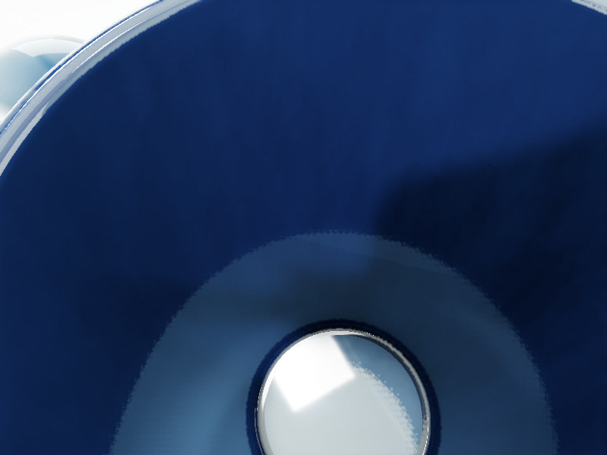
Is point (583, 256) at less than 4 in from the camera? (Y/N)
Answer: Y.
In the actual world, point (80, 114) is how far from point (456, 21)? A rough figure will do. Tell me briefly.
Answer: Roughly 2 in in a straight line.
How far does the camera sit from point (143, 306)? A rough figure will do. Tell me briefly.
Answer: 3 in from the camera.
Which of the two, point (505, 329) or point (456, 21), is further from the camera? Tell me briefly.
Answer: The farther one is point (505, 329).
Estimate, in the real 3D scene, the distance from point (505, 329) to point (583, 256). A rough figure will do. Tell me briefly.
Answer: Straight line: 1 in.
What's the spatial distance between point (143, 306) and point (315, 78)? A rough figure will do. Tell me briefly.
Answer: Close to 2 in.
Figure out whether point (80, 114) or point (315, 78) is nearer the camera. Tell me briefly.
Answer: Point (80, 114) is in front.
